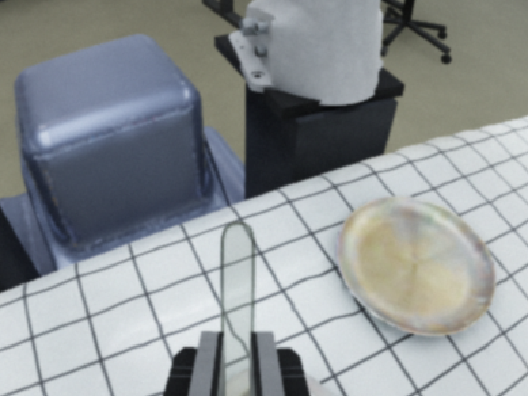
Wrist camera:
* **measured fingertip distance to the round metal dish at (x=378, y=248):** 24.7 centimetres
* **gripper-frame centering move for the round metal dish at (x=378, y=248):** 11.2 centimetres right / 3.1 centimetres down
